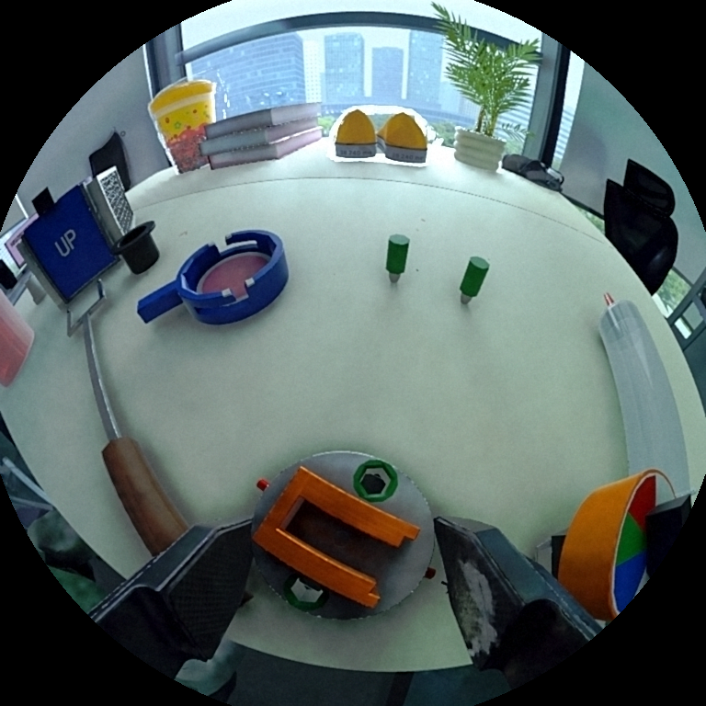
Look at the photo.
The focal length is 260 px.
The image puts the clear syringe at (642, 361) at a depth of eight centimetres.
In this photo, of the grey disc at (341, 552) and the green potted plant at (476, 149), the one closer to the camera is the grey disc.
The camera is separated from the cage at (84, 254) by fourteen centimetres.
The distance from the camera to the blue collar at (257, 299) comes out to thirteen centimetres.
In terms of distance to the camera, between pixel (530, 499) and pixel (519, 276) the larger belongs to pixel (519, 276).
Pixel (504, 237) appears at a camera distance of nineteen centimetres.
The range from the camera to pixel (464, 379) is eleven centimetres.
